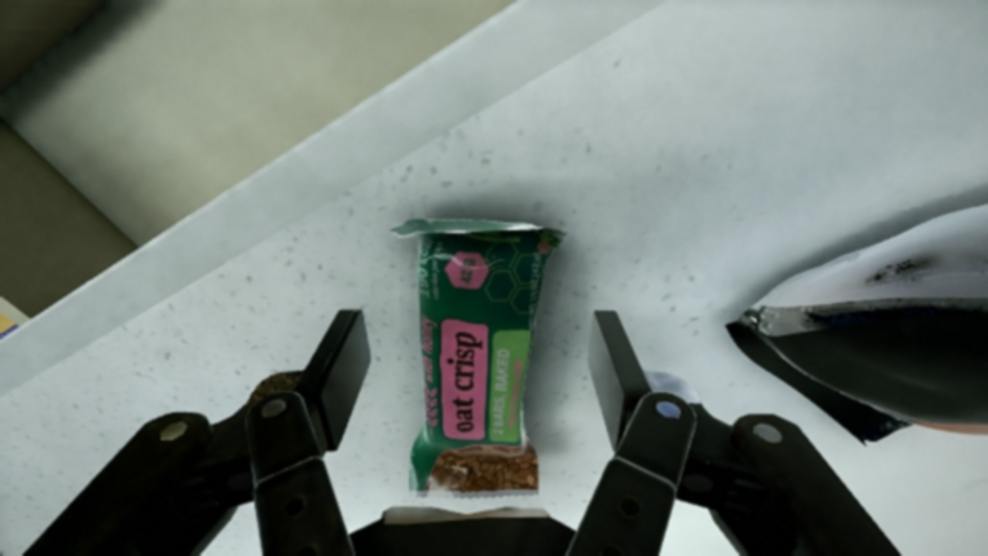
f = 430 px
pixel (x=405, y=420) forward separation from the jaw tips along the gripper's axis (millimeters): 20
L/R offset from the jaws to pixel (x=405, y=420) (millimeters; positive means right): -36
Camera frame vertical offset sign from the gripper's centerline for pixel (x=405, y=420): down
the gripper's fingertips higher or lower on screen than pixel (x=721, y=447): higher
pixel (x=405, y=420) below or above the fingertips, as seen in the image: below
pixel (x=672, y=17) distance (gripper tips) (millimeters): 106
